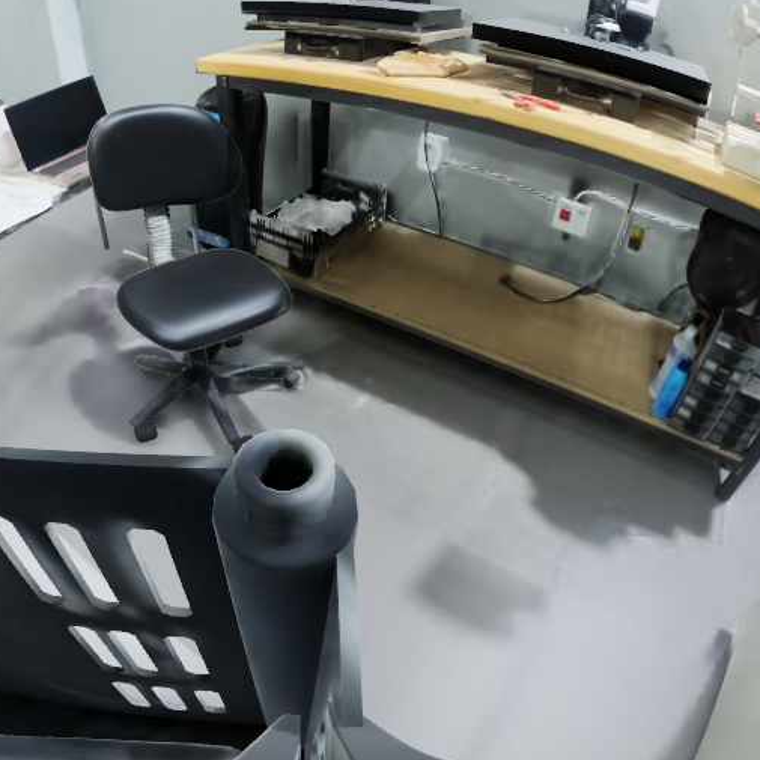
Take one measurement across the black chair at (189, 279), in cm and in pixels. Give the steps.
Real size ~ 41.3 cm
Edge pixels: (117, 291), (270, 266)
Size in pixels = sqrt((270 - 117)**2 + (291 - 266)**2) = 155 px
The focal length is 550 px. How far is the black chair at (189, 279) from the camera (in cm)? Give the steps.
Depth = focal length * real size / size in pixels = 550 * 41.3 / 155 = 146.5 cm
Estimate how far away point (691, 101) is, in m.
0.990
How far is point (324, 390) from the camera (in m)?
1.625
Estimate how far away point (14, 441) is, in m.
1.456
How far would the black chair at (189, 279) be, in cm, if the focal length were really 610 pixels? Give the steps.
Depth = focal length * real size / size in pixels = 610 * 41.3 / 155 = 162.5 cm
